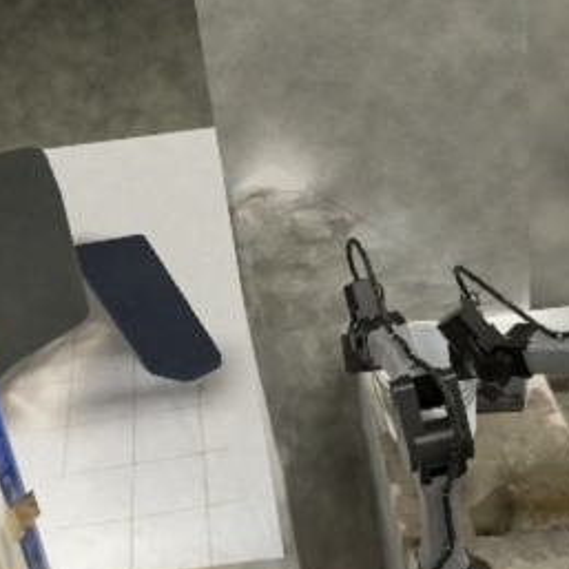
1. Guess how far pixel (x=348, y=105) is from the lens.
Approx. 2.04m
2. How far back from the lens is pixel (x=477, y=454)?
Approx. 2.07m
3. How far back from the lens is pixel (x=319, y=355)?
Approx. 2.38m
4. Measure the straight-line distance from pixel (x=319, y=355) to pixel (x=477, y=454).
Approx. 0.44m
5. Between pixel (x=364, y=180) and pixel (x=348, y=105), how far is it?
Approx. 0.17m
